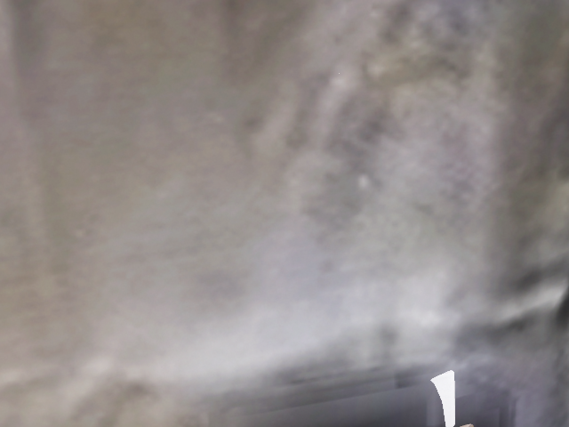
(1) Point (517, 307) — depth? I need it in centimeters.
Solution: ~113.7 cm
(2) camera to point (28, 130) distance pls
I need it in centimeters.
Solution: ~102.2 cm
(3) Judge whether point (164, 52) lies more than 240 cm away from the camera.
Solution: nope
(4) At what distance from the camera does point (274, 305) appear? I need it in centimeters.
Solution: ~110.2 cm
